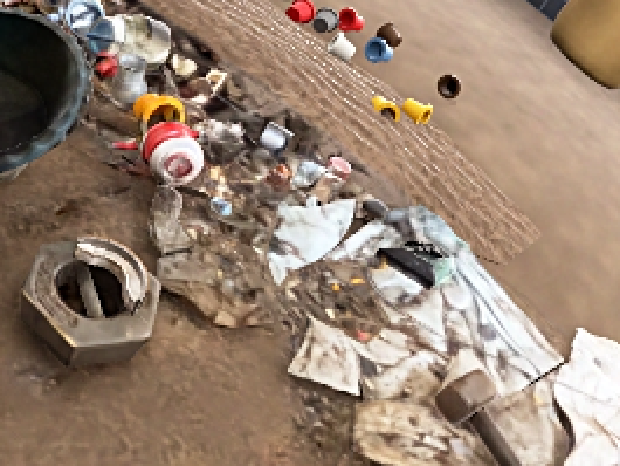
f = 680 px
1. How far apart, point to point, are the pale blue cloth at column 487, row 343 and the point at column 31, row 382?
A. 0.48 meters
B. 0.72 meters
B
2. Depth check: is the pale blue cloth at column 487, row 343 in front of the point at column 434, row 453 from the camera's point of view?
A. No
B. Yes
A
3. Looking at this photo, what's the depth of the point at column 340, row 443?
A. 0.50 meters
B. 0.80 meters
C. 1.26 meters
B
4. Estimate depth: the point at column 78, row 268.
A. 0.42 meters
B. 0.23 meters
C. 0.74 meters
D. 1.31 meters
C
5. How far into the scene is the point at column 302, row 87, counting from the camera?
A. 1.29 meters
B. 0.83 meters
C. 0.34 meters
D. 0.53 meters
A
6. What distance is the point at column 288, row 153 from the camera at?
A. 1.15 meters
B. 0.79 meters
A
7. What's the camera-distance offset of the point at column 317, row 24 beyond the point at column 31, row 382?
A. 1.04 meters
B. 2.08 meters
A
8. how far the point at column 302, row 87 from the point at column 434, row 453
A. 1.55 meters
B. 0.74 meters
B
